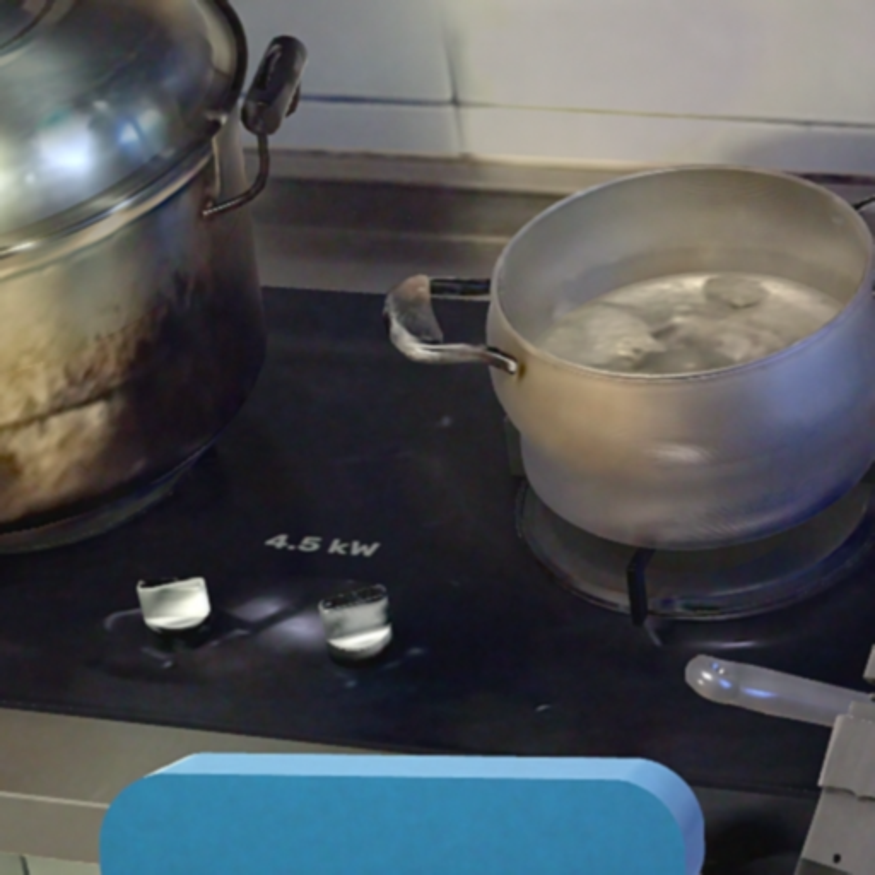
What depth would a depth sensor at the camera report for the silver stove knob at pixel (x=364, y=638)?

1.7 meters

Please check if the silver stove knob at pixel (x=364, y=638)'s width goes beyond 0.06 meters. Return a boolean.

false

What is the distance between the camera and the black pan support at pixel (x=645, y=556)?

1.7 meters

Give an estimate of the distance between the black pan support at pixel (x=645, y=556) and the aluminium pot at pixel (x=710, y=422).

0.1 meters

